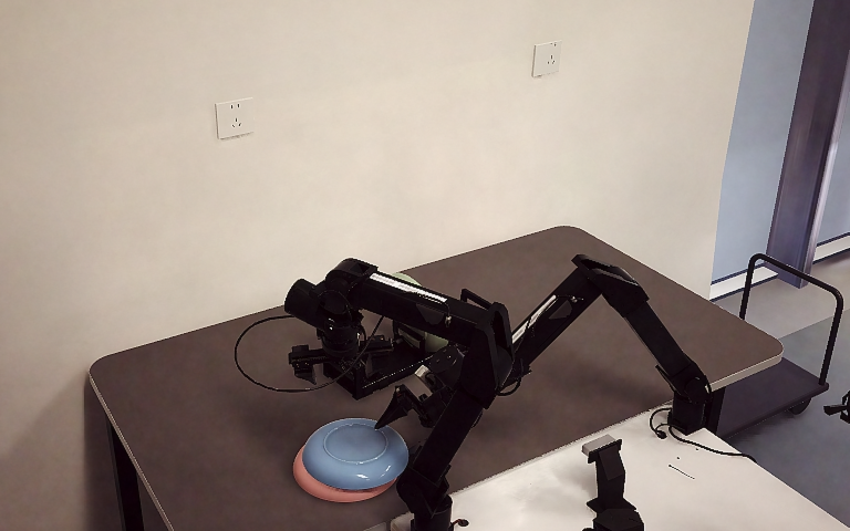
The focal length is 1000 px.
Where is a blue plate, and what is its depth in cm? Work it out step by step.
Pixel: (376, 451)
Edge pixels: (302, 454), (408, 454)
Apparent size = 408 − 302 = 106 px
True size ≈ 19.3 cm
Depth = focal length × true size ÷ apparent size = 1000 × 19.3 ÷ 106 = 182.1 cm
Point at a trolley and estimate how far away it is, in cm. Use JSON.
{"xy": [748, 393], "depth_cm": 318.7}
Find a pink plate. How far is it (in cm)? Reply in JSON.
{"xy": [352, 496], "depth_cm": 177.2}
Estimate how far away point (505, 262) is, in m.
2.597
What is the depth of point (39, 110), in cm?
187.6
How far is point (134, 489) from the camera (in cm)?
220.5
